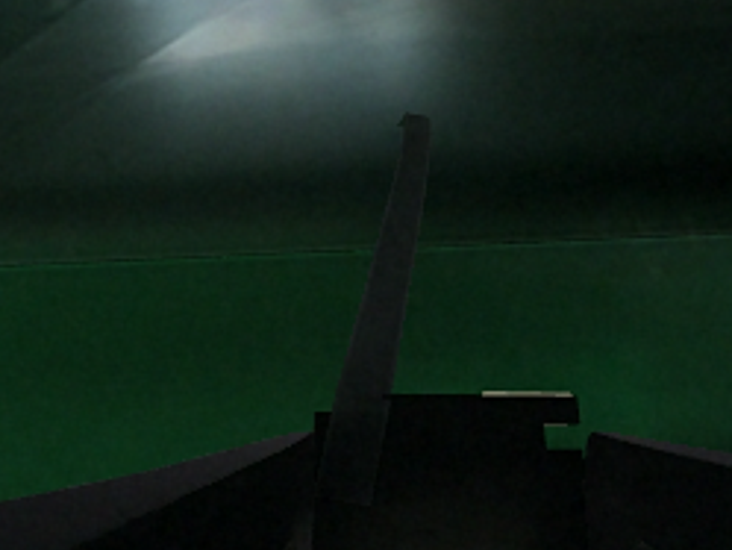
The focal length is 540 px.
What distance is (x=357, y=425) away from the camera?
7.1 centimetres

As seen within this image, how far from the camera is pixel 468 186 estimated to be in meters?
0.202

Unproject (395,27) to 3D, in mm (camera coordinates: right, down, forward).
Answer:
(14, -102, 231)

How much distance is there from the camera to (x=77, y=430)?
0.182 m

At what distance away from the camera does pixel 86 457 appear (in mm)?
179

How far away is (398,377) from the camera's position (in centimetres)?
18.0

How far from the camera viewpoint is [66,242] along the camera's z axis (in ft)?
0.672

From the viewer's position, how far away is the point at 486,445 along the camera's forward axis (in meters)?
0.070

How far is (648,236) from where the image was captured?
0.191 m

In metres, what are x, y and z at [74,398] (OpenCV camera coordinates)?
(-0.095, 0.042, 0.186)

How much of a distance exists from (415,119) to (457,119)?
0.201 ft

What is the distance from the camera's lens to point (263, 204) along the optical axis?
0.205m

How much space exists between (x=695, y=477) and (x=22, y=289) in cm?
21.7

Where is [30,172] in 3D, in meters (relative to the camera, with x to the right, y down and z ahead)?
(-0.125, -0.038, 0.217)
